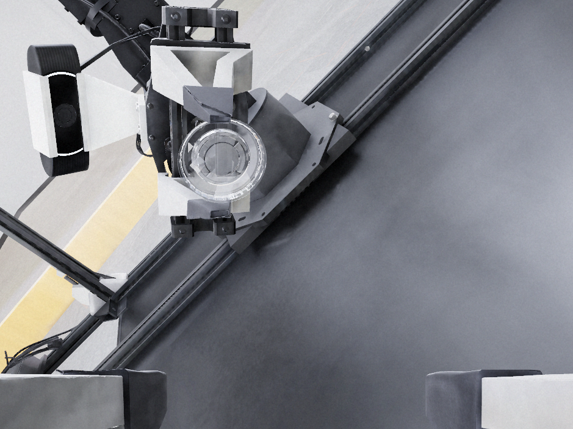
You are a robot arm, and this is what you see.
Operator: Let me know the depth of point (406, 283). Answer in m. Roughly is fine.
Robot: Somewhere near 0.39 m.
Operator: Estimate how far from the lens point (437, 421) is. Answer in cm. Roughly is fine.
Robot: It's about 12 cm away.
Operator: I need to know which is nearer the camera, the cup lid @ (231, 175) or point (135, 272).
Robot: Going with the cup lid @ (231, 175).
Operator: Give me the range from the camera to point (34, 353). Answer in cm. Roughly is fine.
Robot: Roughly 76 cm.
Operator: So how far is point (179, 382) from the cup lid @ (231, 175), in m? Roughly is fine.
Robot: 0.32 m or so.
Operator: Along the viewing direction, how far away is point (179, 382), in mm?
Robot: I'd estimate 524 mm.
